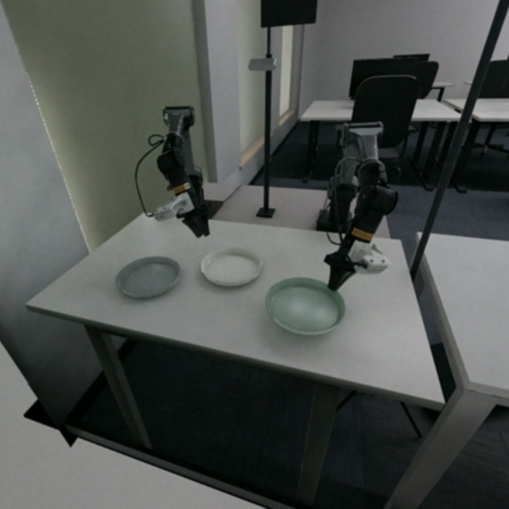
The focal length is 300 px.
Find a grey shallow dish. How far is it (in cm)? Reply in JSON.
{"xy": [134, 278], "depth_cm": 89.5}
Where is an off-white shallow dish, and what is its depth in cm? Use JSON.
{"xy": [219, 266], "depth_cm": 92.7}
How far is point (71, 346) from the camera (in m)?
1.22
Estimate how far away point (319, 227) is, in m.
1.17
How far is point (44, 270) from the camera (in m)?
1.06
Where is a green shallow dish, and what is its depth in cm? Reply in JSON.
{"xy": [292, 298], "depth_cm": 75.1}
